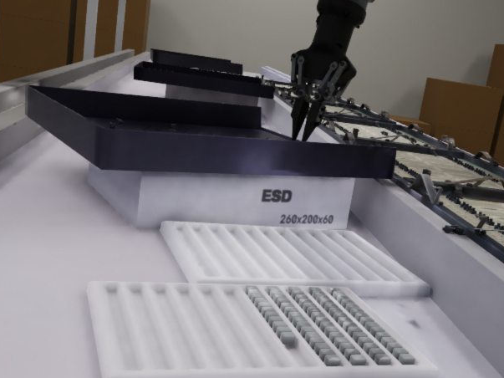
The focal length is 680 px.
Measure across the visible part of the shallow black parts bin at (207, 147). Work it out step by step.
Actual size ≈ 42.0 cm
Edge pixels: (37, 124), (395, 158)
Size in the image = √((395 - 37)² + (158 - 124)²) = 360 px
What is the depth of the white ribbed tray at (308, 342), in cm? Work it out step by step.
Actual size ≈ 21.5 cm
Edge pixels: (94, 337), (402, 337)
Size in the image = 402 - 94 = 308 px
Distance from the camera = focal length · actual size / size in the image = 680 · 21.5 / 308 = 47.5 cm
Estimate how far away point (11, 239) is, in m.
0.599
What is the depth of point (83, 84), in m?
1.646
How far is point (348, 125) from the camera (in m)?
1.452
